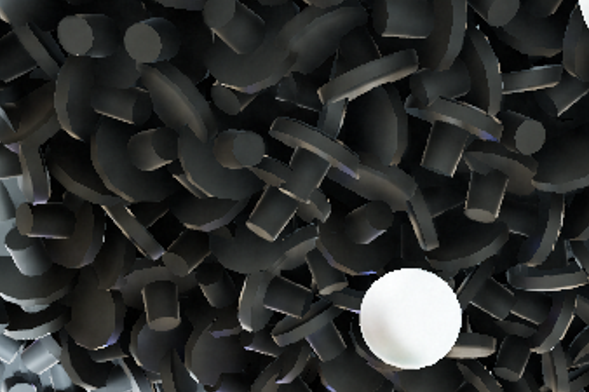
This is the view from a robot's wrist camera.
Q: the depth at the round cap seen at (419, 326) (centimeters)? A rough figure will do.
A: 12 centimeters
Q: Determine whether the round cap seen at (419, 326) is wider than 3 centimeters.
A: No
